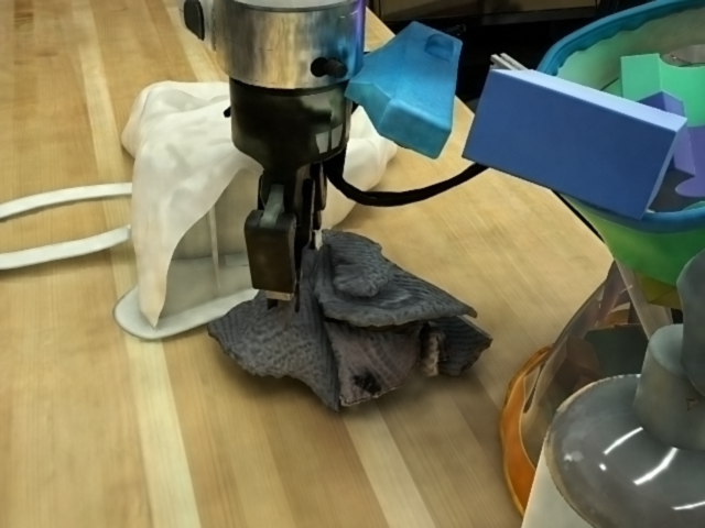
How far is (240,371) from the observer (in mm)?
609

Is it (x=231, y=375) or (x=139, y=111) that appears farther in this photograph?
(x=139, y=111)

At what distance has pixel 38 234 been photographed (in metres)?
0.75

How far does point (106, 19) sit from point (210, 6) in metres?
0.79

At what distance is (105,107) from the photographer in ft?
3.17

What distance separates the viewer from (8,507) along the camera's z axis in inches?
19.88

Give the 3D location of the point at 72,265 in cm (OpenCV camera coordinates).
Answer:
(-23.2, 0.1, 70.9)

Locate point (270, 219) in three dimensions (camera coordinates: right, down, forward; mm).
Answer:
(-48, -26, 506)

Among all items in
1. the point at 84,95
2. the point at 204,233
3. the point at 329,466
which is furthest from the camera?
the point at 84,95

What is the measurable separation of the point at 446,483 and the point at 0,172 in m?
0.55

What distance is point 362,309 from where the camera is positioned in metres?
0.57

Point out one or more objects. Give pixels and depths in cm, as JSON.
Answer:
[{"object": "blue toy block", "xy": [610, 146], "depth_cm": 31.7}]

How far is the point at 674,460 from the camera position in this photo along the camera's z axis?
0.29 m

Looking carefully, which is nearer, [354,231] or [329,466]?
[329,466]

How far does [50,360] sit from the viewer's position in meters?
0.61

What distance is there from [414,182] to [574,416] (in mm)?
554

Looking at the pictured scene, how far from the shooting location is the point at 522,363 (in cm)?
62.6

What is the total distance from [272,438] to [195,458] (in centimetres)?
5.1
